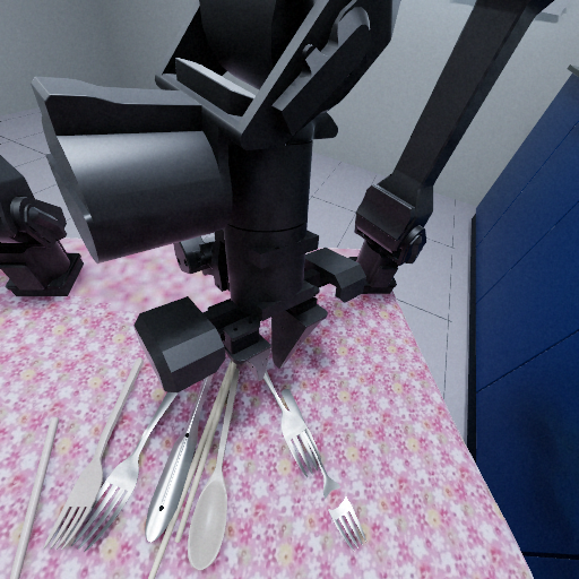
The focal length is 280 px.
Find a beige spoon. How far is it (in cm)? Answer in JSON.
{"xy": [209, 528], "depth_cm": 23.7}
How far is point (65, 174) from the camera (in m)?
0.113
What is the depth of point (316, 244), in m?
0.192
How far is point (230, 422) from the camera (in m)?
0.289
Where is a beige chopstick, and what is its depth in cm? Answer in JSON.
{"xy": [34, 494], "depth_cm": 23.5}
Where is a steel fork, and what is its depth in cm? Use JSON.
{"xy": [290, 423], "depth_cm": 29.8}
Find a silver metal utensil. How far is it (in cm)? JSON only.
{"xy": [163, 503], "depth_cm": 23.7}
